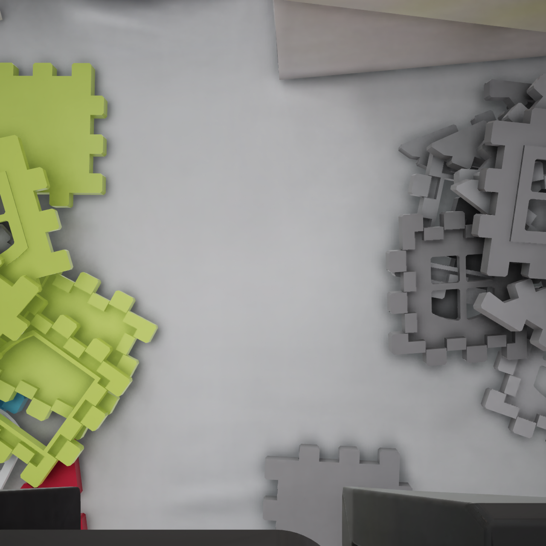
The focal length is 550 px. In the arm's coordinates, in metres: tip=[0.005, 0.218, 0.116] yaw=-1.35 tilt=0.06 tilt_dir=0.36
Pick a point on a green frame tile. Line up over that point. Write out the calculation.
Green frame tile: pixel (103, 383)
Going straight down, the gripper lands at: (238, 426)
Gap right in the picture ≈ -0.047 m
Gap up in the picture ≈ 0.018 m
Picture right, in the arm's axes = (cos(yaw), sin(yaw)) = (cos(-1.35), sin(-1.35)) = (0.219, -0.976)
Picture up, in the arm's axes = (-sin(yaw), cos(yaw)) = (0.976, 0.219)
Move = gap right · picture right + gap up · picture up = -0.047 · (0.219, -0.976) + 0.018 · (0.976, 0.219) = (0.007, 0.050) m
Target = tip + move = (0.005, 0.218) + (0.007, 0.050) = (0.012, 0.268) m
Length of the move = √(0.007² + 0.050²) = 0.050 m
Lined up before moving (within 0.02 m)? 0.050 ≥ 0.02, so no
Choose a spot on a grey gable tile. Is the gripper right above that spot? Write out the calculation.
Grey gable tile: pixel (465, 147)
Going straight down, the gripper lands at: (238, 426)
Gap right in the picture ≈ 0.078 m
Gap up in the picture ≈ 0.098 m
Picture right, in the arm's axes = (cos(yaw), sin(yaw)) = (cos(-1.35), sin(-1.35)) = (0.219, -0.976)
Picture up, in the arm's axes = (-sin(yaw), cos(yaw)) = (0.976, 0.219)
Move = gap right · picture right + gap up · picture up = 0.078 · (0.219, -0.976) + 0.098 · (0.976, 0.219) = (0.113, -0.055) m
Target = tip + move = (0.005, 0.218) + (0.113, -0.055) = (0.118, 0.163) m
Length of the move = √(0.113² + (-0.055)²) = 0.126 m
Lined up (within 0.02 m)? 0.126 ≥ 0.02, so no
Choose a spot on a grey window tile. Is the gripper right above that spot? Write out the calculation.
Grey window tile: pixel (517, 180)
Going straight down, the gripper lands at: (238, 426)
Gap right in the picture ≈ 0.090 m
Gap up in the picture ≈ 0.084 m
Picture right, in the arm's axes = (cos(yaw), sin(yaw)) = (cos(-1.35), sin(-1.35)) = (0.219, -0.976)
Picture up, in the arm's axes = (-sin(yaw), cos(yaw)) = (0.976, 0.219)
Move = gap right · picture right + gap up · picture up = 0.090 · (0.219, -0.976) + 0.084 · (0.976, 0.219) = (0.102, -0.069) m
Target = tip + move = (0.005, 0.218) + (0.102, -0.069) = (0.107, 0.149) m
Length of the move = √(0.102² + (-0.069)²) = 0.123 m
Lined up (within 0.02 m)? 0.123 ≥ 0.02, so no
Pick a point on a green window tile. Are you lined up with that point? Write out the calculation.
Green window tile: pixel (17, 178)
Going straight down, the gripper lands at: (238, 426)
Gap right in the picture ≈ -0.072 m
Gap up in the picture ≈ 0.088 m
Picture right, in the arm's axes = (cos(yaw), sin(yaw)) = (cos(-1.35), sin(-1.35)) = (0.219, -0.976)
Picture up, in the arm's axes = (-sin(yaw), cos(yaw)) = (0.976, 0.219)
Move = gap right · picture right + gap up · picture up = -0.072 · (0.219, -0.976) + 0.088 · (0.976, 0.219) = (0.070, 0.090) m
Target = tip + move = (0.005, 0.218) + (0.070, 0.090) = (0.075, 0.308) m
Length of the move = √(0.070² + 0.090²) = 0.114 m
Lined up (within 0.02 m)? 0.114 ≥ 0.02, so no
